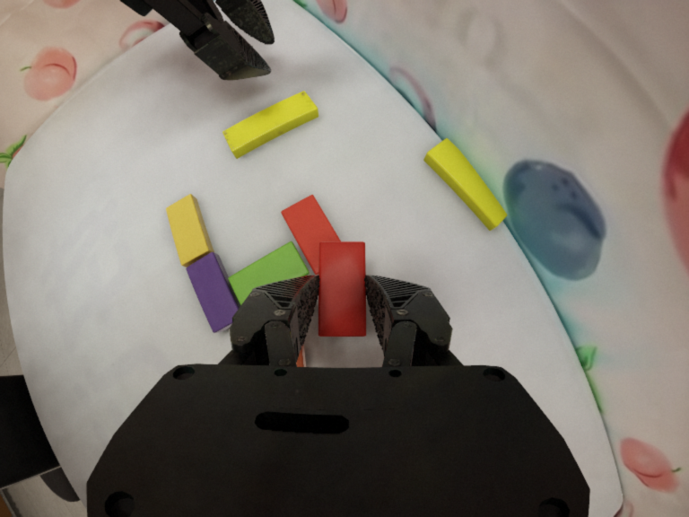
[request] how far between the pale yellow short block near (185, 218) and the light red block near (305, 227)
Use a full sentence.
[reply] The estimated distance from the light red block near (305, 227) to the pale yellow short block near (185, 218) is 0.11 metres.
[request] How far back from the lens is the pale yellow short block near (185, 218)? Use a full sentence.
[reply] In camera coordinates, the pale yellow short block near (185, 218) has a depth of 0.24 metres.
[request] Report the depth value at the long yellow block near (260, 128). Use a full sentence.
[reply] Measured from the camera, the long yellow block near (260, 128) is 0.25 metres away.
[request] What's the camera depth reading for the light red block near (305, 227)? Use a full sentence.
[reply] Looking through the camera, the light red block near (305, 227) is about 0.23 metres away.
[request] Next: the point at (322, 32) or the point at (206, 279), which is closer to the camera? Use a full sentence.
[reply] Of the point at (322, 32) and the point at (206, 279), the one in front from the camera's view is the point at (206, 279).
[request] Find the distance between the point at (91, 102) and the camera. Use a full sentence.
[reply] By my estimate, the point at (91, 102) is 0.29 metres from the camera.
